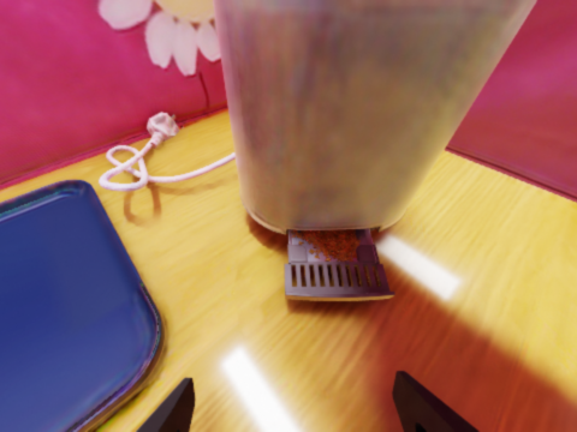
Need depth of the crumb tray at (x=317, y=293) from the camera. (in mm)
approx. 146 millimeters
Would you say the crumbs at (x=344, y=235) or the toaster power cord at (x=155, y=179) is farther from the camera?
the toaster power cord
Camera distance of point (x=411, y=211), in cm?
approx. 22.9 centimeters
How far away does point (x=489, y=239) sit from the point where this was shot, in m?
approx. 0.212 meters
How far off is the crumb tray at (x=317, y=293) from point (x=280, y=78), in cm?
approx. 11.9 centimeters
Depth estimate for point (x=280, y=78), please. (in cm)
approx. 8.8 centimeters
